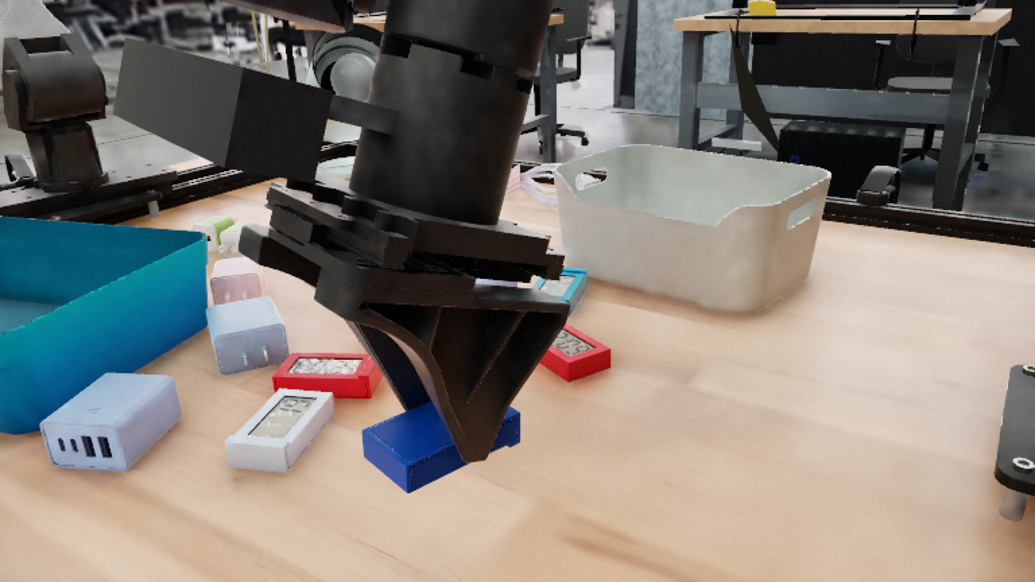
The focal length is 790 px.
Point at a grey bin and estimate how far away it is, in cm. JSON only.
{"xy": [758, 241], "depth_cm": 54.2}
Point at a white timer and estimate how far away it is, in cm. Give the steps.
Pixel: (298, 411)
Edges: (243, 468), (325, 392)
Apparent size = √((325 − 243)² + (468 − 392)²) = 112 px
True size ≈ 6.4 cm
Distance = focal length × true size ÷ apparent size = 790 × 6.4 ÷ 112 = 45.1 cm
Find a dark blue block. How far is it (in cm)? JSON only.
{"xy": [403, 443], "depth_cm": 32.3}
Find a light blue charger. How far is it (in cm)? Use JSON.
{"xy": [116, 423], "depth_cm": 40.6}
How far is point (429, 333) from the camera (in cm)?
27.1
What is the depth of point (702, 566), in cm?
33.7
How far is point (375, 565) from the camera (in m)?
0.344
